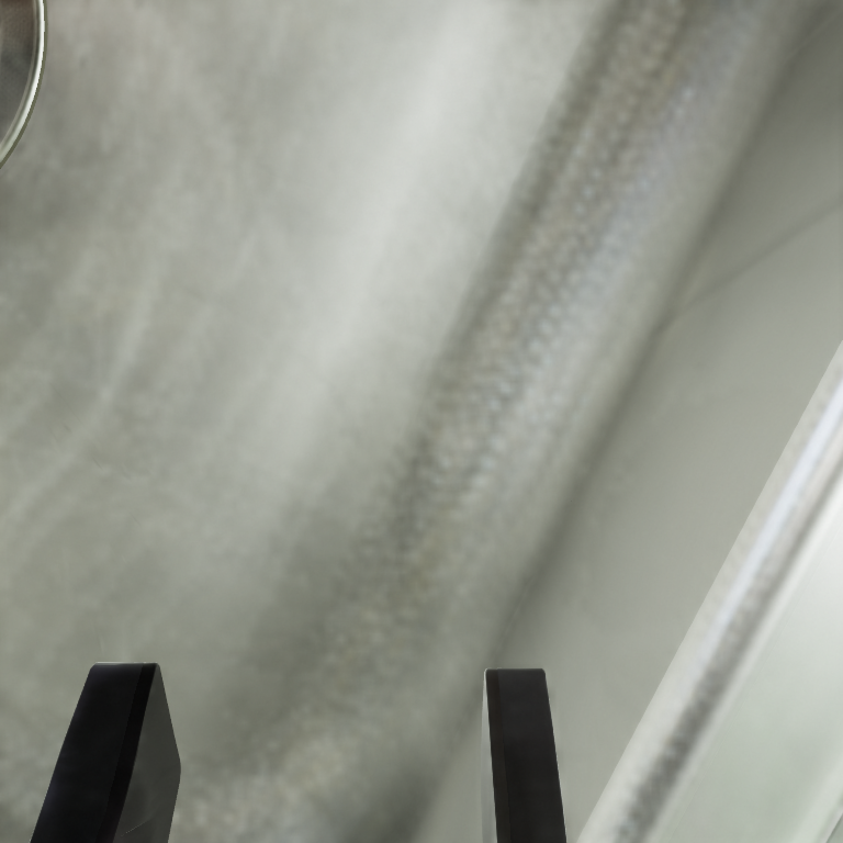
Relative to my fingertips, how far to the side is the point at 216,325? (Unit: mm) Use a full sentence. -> I need to move sideways to line up with the point at 216,325, and the move is 45 mm left.
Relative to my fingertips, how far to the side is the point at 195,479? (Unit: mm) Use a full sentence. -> I need to move sideways to line up with the point at 195,479, and the move is 52 mm left.
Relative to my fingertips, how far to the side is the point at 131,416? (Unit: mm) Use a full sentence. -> I need to move sideways to line up with the point at 131,416, and the move is 70 mm left.
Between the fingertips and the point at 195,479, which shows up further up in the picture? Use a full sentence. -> The point at 195,479 is further up in the picture.
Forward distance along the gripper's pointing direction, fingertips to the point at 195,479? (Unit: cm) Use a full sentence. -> Counting only the direction the gripper points, the point at 195,479 is ahead of the jaw tips by 14.5 cm.
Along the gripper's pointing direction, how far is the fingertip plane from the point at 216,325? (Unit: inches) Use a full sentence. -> The along-axis distance from the fingertips to the point at 216,325 works out to 6.5 in.
